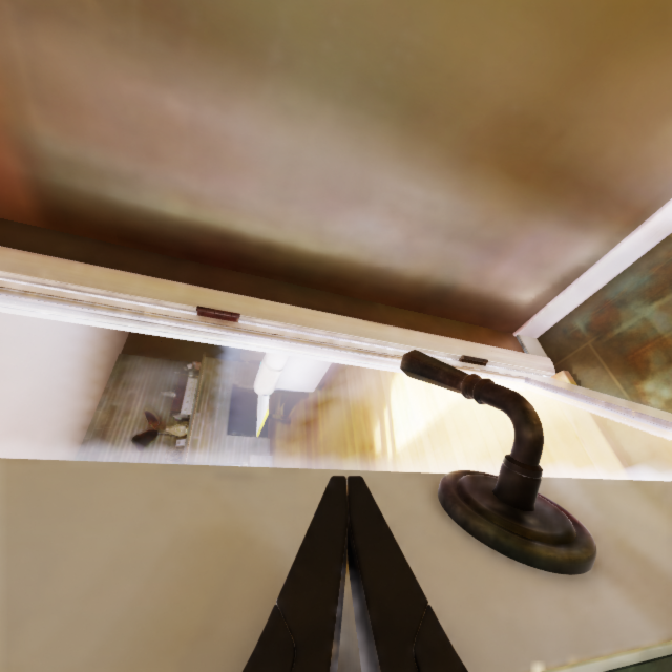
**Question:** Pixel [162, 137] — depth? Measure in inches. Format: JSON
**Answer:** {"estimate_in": 24.6}

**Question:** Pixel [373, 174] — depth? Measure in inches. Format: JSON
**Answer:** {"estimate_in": 28.1}

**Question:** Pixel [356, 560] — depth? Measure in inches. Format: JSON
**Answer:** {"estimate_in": 2.7}

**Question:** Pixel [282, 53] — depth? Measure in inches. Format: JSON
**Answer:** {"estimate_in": 21.5}

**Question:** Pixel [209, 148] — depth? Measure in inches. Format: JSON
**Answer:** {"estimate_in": 25.5}

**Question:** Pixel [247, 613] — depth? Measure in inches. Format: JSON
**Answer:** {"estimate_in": 3.4}

